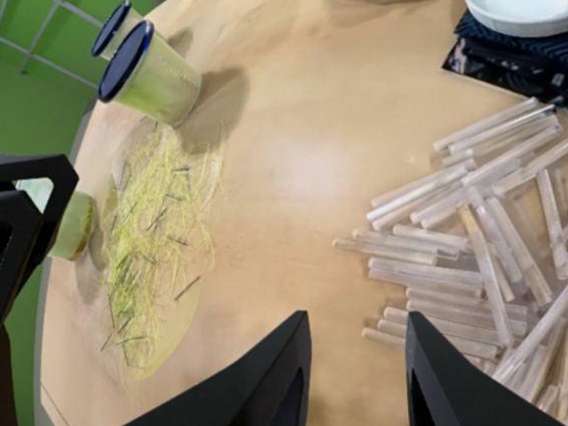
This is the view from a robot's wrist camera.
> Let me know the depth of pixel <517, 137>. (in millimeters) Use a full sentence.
Along the camera's viewing axis, pixel <517, 137> is 177mm out.
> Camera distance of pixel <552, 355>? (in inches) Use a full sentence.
Pixel <552, 355> has a depth from the camera of 5.3in.
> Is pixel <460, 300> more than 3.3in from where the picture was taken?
Yes
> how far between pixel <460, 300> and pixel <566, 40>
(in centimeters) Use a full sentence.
Pixel <460, 300> and pixel <566, 40> sit about 17.6cm from each other.
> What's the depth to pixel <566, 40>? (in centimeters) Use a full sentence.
From the viewpoint of this photo, pixel <566, 40> is 16.6cm away.
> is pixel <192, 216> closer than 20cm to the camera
No
